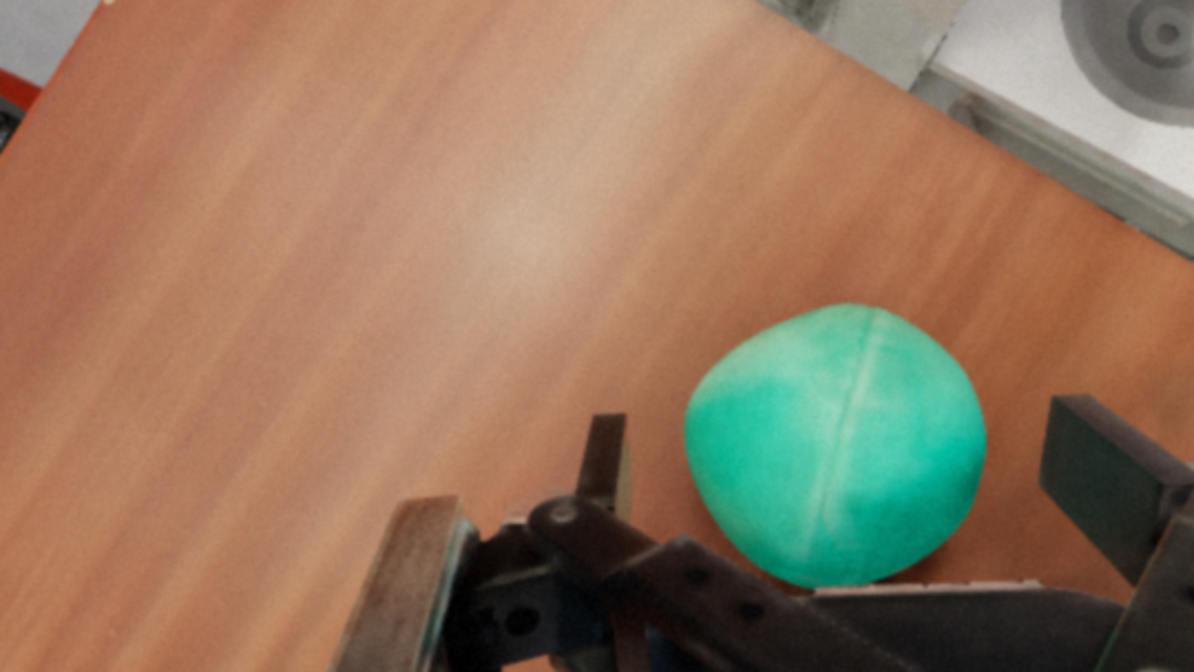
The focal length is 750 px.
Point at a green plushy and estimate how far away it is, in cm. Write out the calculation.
Position in the image: (883, 458)
Edges: (709, 512), (970, 381)
Span in pixels = sqrt((970 - 709)^2 + (512 - 381)^2) = 292 px
Actual span ≈ 5.8 cm
Depth = focal length * actual span / span in pixels = 750 * 5.8 / 292 = 14.9 cm
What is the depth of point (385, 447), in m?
0.21
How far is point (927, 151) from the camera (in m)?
0.20
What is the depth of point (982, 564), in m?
0.20
